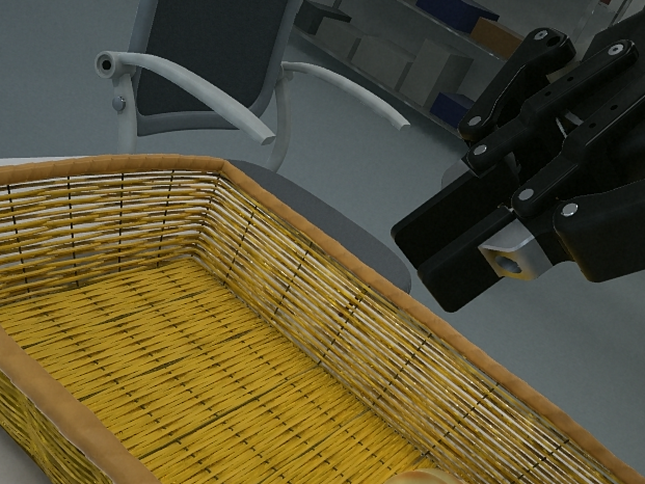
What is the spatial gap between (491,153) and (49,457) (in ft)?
0.725

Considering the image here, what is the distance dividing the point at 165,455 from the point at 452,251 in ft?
0.692

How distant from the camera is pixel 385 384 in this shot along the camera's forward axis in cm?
55.3

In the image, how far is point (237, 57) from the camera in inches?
65.53

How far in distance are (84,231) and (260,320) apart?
0.133 m

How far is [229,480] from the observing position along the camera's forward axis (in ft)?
1.434

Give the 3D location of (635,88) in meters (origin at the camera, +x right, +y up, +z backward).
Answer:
(0.101, 0.049, -0.282)

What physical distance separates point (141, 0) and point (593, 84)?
1155mm

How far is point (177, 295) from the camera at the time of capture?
0.570 metres

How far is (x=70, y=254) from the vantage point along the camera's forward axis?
20.61 inches

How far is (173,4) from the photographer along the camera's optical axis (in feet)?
4.696

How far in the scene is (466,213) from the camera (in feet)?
1.047

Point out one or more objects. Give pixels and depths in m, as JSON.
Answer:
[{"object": "yellow basket", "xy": [139, 437], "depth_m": 0.434}]

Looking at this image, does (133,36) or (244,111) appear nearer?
(244,111)

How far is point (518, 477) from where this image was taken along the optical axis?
516 mm

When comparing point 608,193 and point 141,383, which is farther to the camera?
point 141,383

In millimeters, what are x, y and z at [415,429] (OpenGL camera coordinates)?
(58, -117, -541)

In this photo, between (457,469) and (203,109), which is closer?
(457,469)
